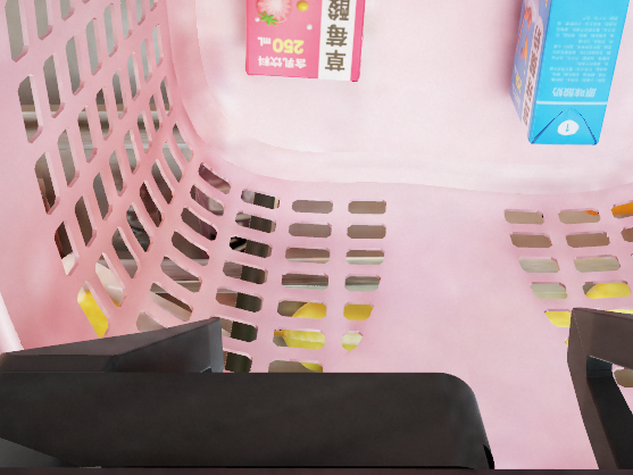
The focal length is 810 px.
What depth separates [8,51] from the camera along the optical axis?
284 mm

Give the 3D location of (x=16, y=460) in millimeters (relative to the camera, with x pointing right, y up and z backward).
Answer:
(-38, -28, -105)

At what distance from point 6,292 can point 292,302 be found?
16.33 inches

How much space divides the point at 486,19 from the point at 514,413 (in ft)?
0.746

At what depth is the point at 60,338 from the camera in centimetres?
33.2

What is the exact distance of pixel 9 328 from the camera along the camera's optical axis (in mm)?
299

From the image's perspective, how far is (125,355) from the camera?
122 mm

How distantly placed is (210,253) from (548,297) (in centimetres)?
35.2

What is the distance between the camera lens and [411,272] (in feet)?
1.509

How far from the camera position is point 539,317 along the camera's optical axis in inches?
17.15

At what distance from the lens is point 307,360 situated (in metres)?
0.411

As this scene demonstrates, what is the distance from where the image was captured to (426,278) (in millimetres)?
456

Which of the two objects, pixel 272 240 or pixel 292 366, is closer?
pixel 272 240

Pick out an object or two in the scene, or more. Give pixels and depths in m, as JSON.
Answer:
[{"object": "blue drink carton", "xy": [555, 27], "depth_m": 0.405}]

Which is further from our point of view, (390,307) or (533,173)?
(533,173)

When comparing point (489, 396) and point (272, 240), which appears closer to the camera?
point (489, 396)

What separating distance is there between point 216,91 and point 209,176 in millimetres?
368

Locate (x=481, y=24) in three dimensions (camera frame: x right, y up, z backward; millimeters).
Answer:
(97, 125, -470)
